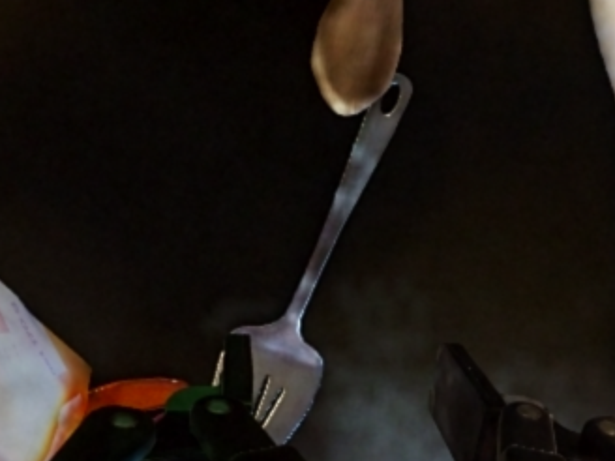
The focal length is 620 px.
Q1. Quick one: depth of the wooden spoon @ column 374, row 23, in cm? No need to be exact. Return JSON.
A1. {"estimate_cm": 32}

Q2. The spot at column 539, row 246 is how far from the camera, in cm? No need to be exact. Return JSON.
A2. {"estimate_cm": 36}

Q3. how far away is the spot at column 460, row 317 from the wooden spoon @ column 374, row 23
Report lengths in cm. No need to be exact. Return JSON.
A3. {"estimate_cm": 18}

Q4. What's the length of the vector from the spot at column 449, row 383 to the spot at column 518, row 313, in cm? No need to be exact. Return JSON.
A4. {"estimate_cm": 23}

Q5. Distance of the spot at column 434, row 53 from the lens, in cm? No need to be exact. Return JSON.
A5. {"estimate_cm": 33}

